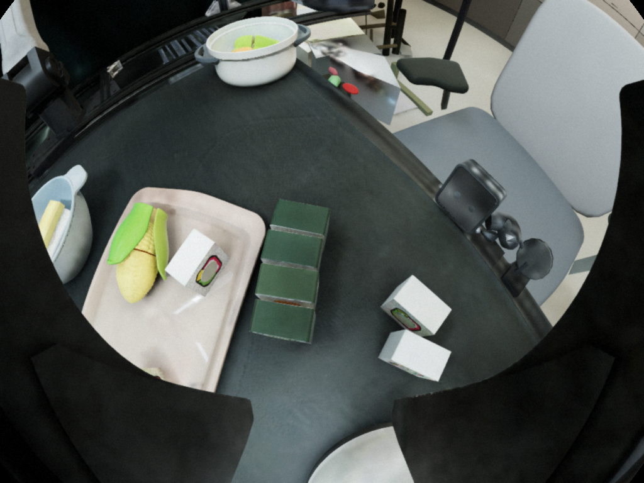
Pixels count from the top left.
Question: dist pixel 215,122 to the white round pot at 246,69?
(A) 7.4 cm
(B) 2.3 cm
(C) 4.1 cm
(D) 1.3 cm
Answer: A

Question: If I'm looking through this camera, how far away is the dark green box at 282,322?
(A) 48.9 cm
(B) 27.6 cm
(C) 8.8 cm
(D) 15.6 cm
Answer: D

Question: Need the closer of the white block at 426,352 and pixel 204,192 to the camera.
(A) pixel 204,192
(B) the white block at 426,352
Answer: B

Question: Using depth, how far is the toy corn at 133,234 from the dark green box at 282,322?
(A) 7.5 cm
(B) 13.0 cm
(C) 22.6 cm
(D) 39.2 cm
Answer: B

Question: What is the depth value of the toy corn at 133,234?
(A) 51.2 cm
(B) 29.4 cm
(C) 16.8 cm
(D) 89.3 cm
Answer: C

